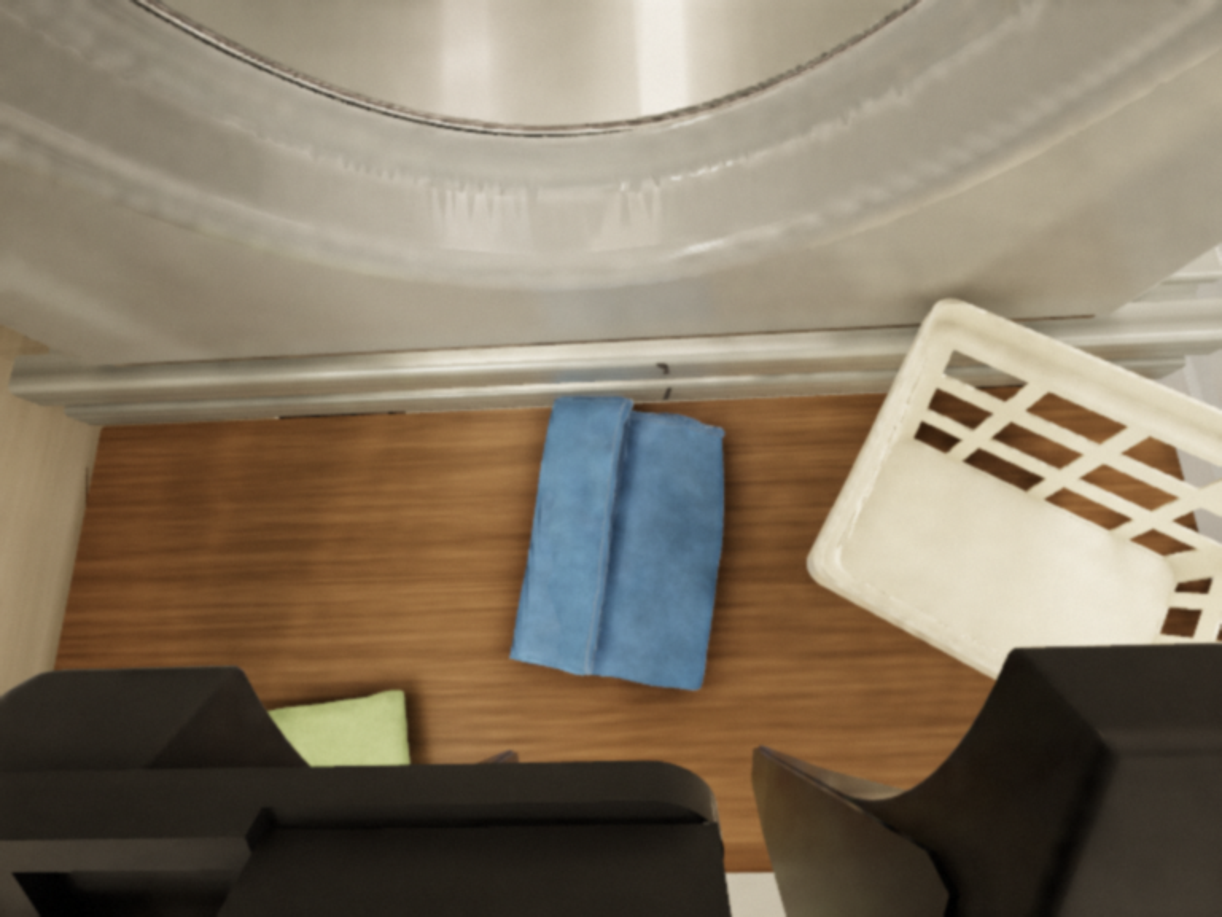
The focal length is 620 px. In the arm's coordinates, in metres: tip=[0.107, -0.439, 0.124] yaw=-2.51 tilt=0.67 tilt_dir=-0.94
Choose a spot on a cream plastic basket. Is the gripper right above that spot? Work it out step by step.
Cream plastic basket: at (931, 580)
Spot straight below the gripper: (636, 718)
Offset right in the picture ≈ 0.112 m
Offset up in the picture ≈ 0.046 m
Picture right, in the arm's axes = (cos(yaw), sin(yaw)) = (cos(-2.51), sin(-2.51)) = (-0.807, -0.590)
Picture up, in the arm's axes = (-sin(yaw), cos(yaw)) = (0.590, -0.807)
Move = offset right × picture right + offset up × picture up = 0.112 × (-0.807, -0.590) + 0.046 × (0.590, -0.807) = (-0.063, -0.103) m
New position = tip + move = (0.107, -0.439) + (-0.063, -0.103) = (0.044, -0.542) m
Length of the move = √((-0.063)² + (-0.103)²) = 0.121 m
Lined up (within 0.02 m)? 0.121 ≥ 0.02, so no
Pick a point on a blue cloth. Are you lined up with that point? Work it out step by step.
Blue cloth: at (653, 486)
Spot straight below the gripper: (636, 718)
Offset right in the picture ≈ 0.009 m
Offset up in the picture ≈ 0.084 m
Picture right, in the arm's axes = (cos(yaw), sin(yaw)) = (cos(-2.51), sin(-2.51)) = (-0.807, -0.590)
Picture up, in the arm's axes = (-sin(yaw), cos(yaw)) = (0.590, -0.807)
Move = offset right × picture right + offset up × picture up = 0.009 × (-0.807, -0.590) + 0.084 × (0.590, -0.807) = (0.042, -0.073) m
New position = tip + move = (0.107, -0.439) + (0.042, -0.073) = (0.149, -0.512) m
Length of the move = √(0.042² + (-0.073)²) = 0.084 m
Lined up (within 0.02 m)? 0.084 ≥ 0.02, so no
